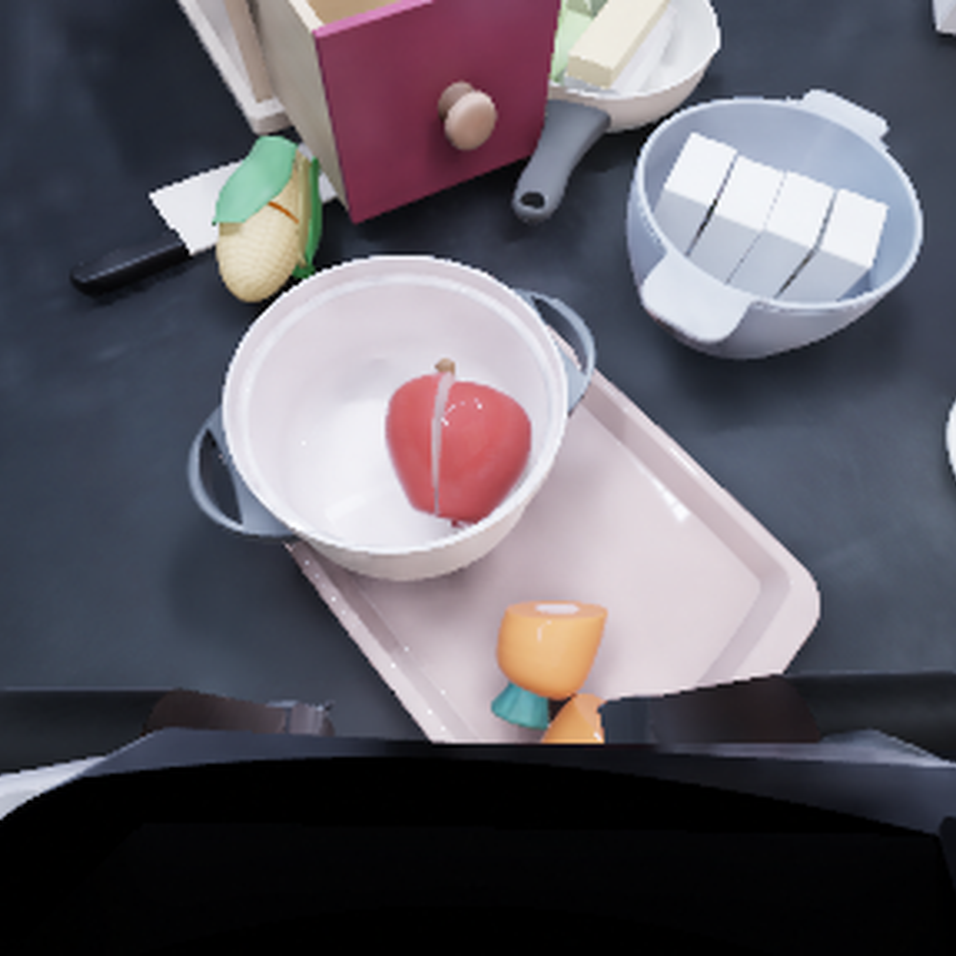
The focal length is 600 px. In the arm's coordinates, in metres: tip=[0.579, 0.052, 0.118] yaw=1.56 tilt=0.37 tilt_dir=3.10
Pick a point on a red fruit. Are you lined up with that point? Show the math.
Red fruit: pixel (443, 419)
Spot straight below the gripper: (461, 722)
Gap right in the picture ~ -0.007 m
Gap up in the picture ~ 0.095 m
Picture right, in the arm's axes = (cos(yaw), sin(yaw)) = (cos(1.56), sin(1.56)) = (0.011, 1.000)
Picture up, in the arm's axes = (-sin(yaw), cos(yaw)) = (-1.000, 0.011)
Move = gap right * picture right + gap up * picture up = -0.007 * (0.011, 1.000) + 0.095 * (-1.000, 0.011) = (-0.095, -0.006) m
New position = tip + move = (0.579, 0.052) + (-0.095, -0.006) = (0.484, 0.046) m
Distance to move = sqrt((-0.095)**2 + (-0.006)**2) = 0.095 m
Lined up (within 0.02 m)? 0.095 >= 0.02, so no
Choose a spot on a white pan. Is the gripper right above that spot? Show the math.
White pan: pixel (575, 134)
Spot straight below the gripper: (461, 722)
Gap right in the picture ~ 0.056 m
Gap up in the picture ~ 0.271 m
Picture right, in the arm's axes = (cos(yaw), sin(yaw)) = (cos(1.56), sin(1.56)) = (0.011, 1.000)
Picture up, in the arm's axes = (-sin(yaw), cos(yaw)) = (-1.000, 0.011)
Move = gap right * picture right + gap up * picture up = 0.056 * (0.011, 1.000) + 0.271 * (-1.000, 0.011) = (-0.270, 0.059) m
New position = tip + move = (0.579, 0.052) + (-0.270, 0.059) = (0.309, 0.111) m
Distance to move = sqrt((-0.270)**2 + 0.059**2) = 0.276 m
Lined up (within 0.02 m)? 0.276 >= 0.02, so no
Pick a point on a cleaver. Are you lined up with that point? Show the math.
Cleaver: pixel (194, 194)
Spot straight below the gripper: (461, 722)
Gap right in the picture ~ -0.140 m
Gap up in the picture ~ 0.256 m
Picture right, in the arm's axes = (cos(yaw), sin(yaw)) = (cos(1.56), sin(1.56)) = (0.011, 1.000)
Picture up, in the arm's axes = (-sin(yaw), cos(yaw)) = (-1.000, 0.011)
Move = gap right * picture right + gap up * picture up = -0.140 * (0.011, 1.000) + 0.256 * (-1.000, 0.011) = (-0.258, -0.137) m
New position = tip + move = (0.579, 0.052) + (-0.258, -0.137) = (0.321, -0.085) m
Distance to move = sqrt((-0.258)**2 + (-0.137)**2) = 0.292 m
Lined up (within 0.02 m)? 0.292 >= 0.02, so no
